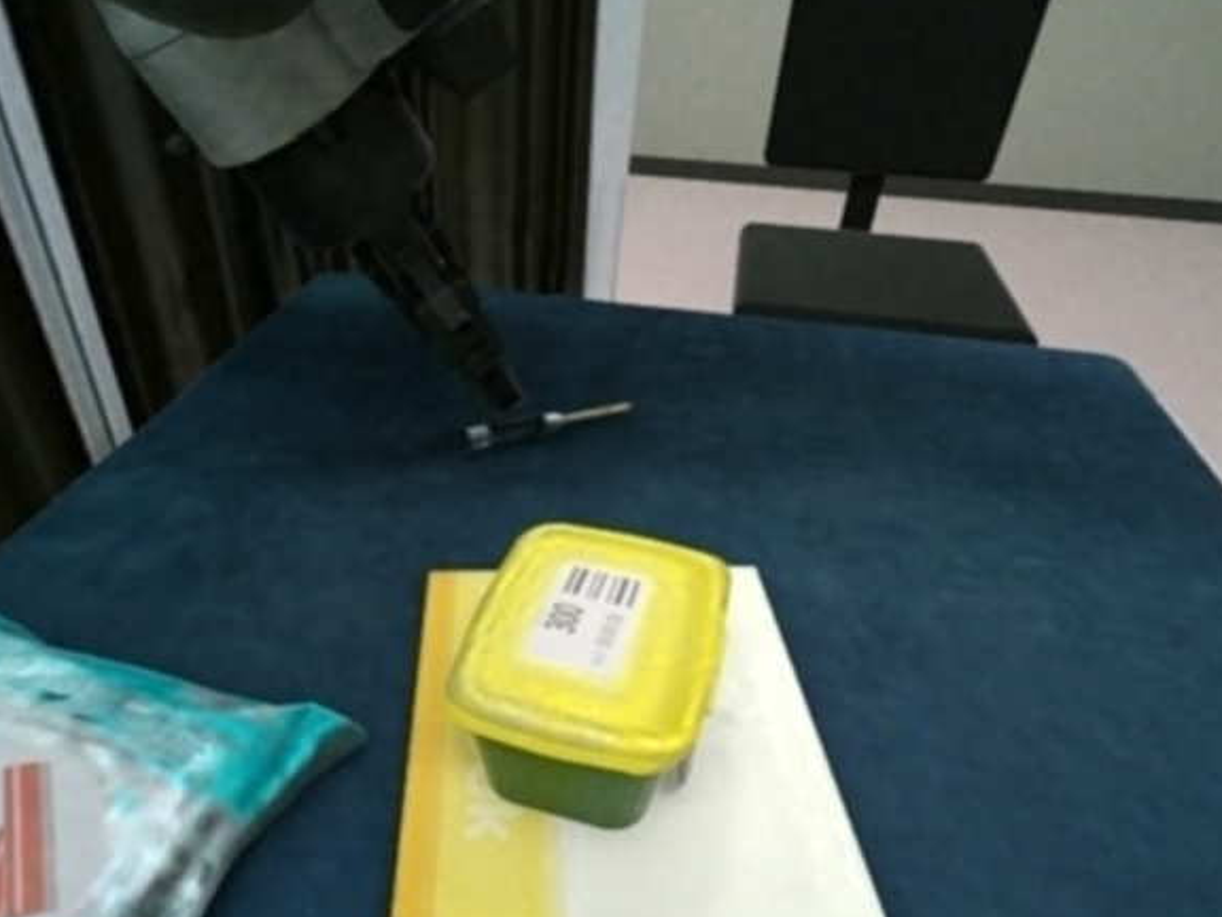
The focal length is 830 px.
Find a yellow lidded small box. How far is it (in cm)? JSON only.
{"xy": [582, 644], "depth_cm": 25.7}
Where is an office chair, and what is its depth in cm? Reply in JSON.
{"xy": [917, 20], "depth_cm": 137.1}
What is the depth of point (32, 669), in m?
0.293
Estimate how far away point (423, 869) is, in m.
0.257
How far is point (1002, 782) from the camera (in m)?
0.298
